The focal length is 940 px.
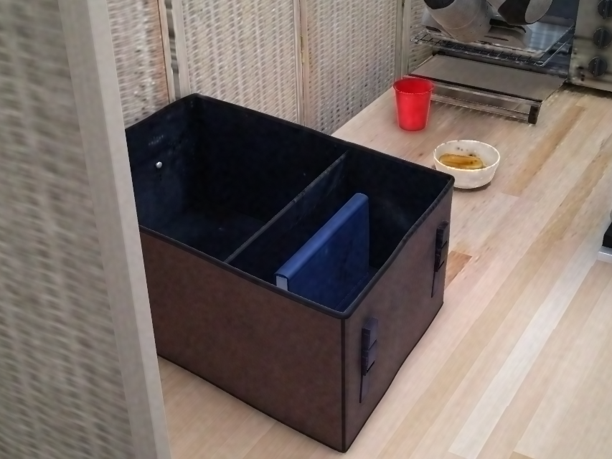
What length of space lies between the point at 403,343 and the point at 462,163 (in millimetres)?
491

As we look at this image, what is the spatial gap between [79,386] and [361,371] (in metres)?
0.442

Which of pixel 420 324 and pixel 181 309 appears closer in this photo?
pixel 181 309

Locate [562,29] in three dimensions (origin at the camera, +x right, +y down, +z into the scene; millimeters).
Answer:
(520, -408, 1893)

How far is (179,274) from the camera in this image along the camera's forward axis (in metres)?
1.108

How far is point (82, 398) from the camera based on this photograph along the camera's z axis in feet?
2.167

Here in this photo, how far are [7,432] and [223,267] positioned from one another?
1.163 ft

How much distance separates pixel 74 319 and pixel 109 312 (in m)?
0.036

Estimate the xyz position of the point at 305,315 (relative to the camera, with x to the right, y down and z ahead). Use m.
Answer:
(-0.001, 0.091, 0.989)

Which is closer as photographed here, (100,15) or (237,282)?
(100,15)

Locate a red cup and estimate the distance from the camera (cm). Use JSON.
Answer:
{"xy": [415, 90], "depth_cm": 177.3}

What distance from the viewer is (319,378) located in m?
1.022

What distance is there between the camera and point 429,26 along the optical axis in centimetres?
172.4

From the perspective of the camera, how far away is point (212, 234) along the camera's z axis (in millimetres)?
1439

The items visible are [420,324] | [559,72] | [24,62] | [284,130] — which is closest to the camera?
[24,62]

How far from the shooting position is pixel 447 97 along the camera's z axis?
6.040 feet

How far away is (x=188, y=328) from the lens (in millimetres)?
1147

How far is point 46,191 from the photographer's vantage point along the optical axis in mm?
570
